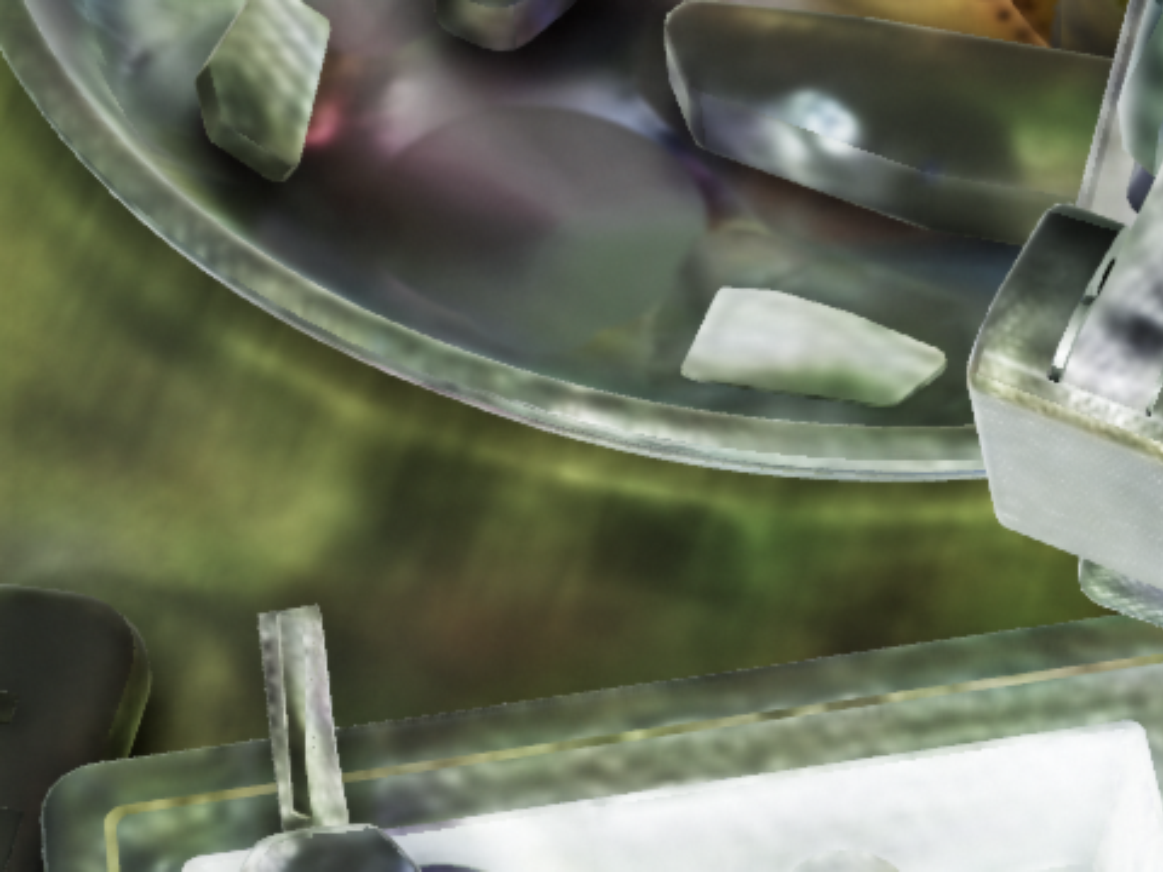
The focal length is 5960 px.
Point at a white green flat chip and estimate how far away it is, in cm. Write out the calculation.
Pixel: (776, 328)
Opposite edges: (700, 330), (941, 370)
Span in the image = sqrt((941 - 700)**2 + (370 - 330)**2) = 244 px
Physical span ~ 3.6 cm
Distance from the camera = focal length * physical span / span in the image = 5960 * 3.6 / 244 = 87.9 cm
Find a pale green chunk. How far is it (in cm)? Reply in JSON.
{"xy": [275, 76], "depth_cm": 88.0}
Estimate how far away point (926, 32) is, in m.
0.88
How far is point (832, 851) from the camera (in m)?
0.79
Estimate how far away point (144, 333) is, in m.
0.88
